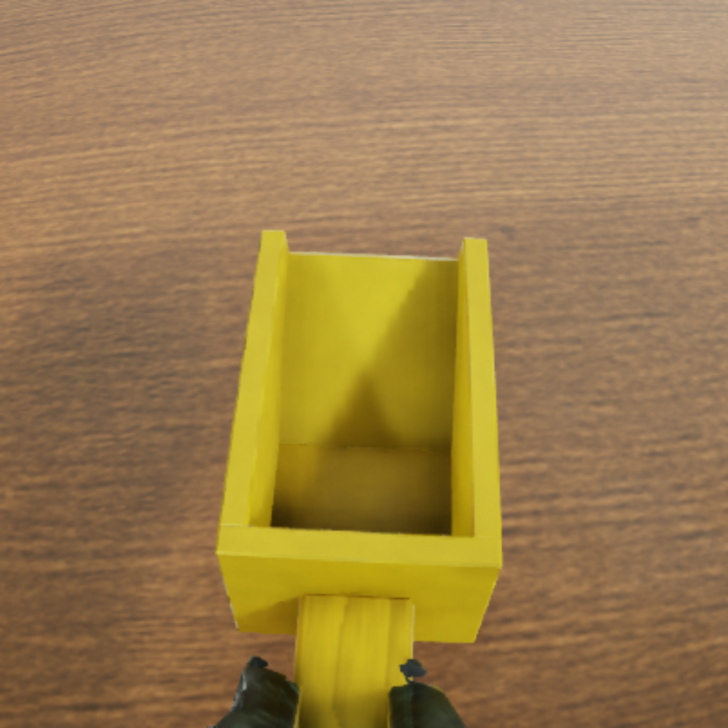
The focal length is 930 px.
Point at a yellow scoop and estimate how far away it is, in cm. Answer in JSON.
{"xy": [404, 363], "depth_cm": 11.8}
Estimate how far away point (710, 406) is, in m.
0.18
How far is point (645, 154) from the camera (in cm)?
21.1
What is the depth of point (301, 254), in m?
0.12
